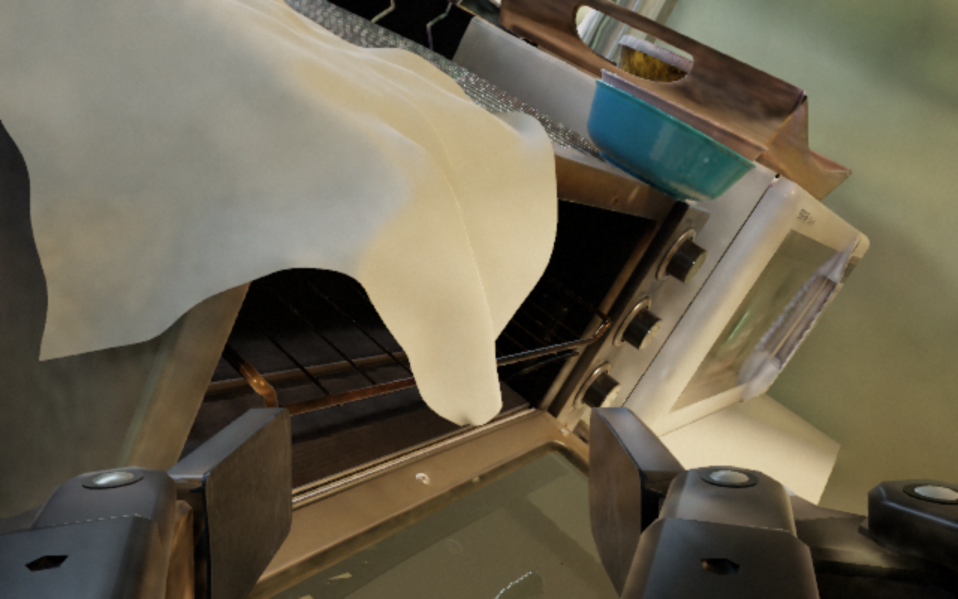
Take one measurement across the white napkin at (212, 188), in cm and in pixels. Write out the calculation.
Actual size ≈ 16.0 cm
Opposite edges: (24, 159), (553, 241)
Apparent size = √((553 − 24)² + (241 − 159)²) = 535 px
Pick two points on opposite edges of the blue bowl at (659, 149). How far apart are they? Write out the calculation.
Actual size ≈ 9.8 cm
Opposite edges: (590, 112), (729, 188)
Apparent size = √((729 − 590)² + (188 − 112)²) = 158 px
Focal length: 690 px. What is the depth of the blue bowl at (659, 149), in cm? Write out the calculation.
Distance from the camera = focal length × actual size ÷ apparent size = 690 × 9.8 ÷ 158 = 42.8 cm
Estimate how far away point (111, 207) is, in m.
0.182
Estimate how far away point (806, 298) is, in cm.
86.8
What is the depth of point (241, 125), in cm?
16.9
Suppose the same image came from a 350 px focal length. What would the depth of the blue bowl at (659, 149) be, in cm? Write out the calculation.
Distance from the camera = focal length × actual size ÷ apparent size = 350 × 9.8 ÷ 158 = 21.7 cm
